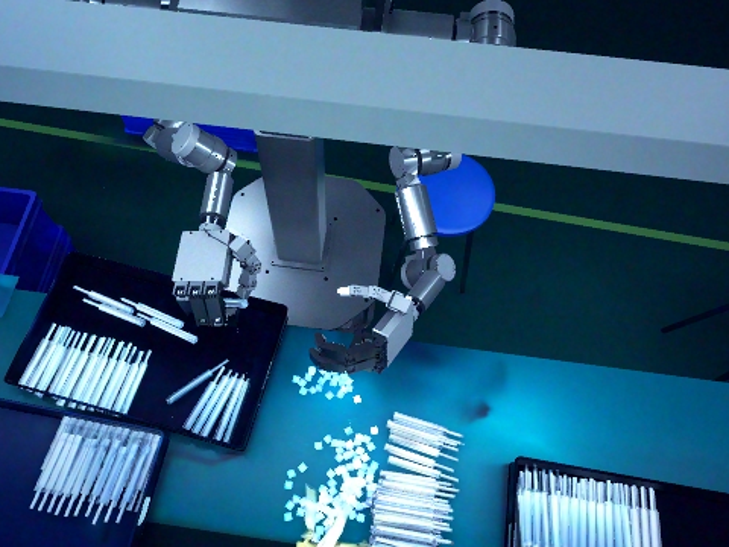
The whitish cylinders at (x=99, y=447) has a depth from the camera of 4 feet.
Comparing the surface at (x=316, y=260) and the surface at (x=659, y=505), the smaller distance from the camera belongs to the surface at (x=659, y=505).
Between the surface at (x=468, y=252) and the surface at (x=149, y=435), the nearer to the camera turns out to be the surface at (x=149, y=435).
The distance from the camera to the surface at (x=331, y=224) is 7 feet.
The distance from the camera to the surface at (x=240, y=398) is 4 feet.
The distance separating the surface at (x=149, y=435) and the surface at (x=465, y=128) is roughly 3 feet.
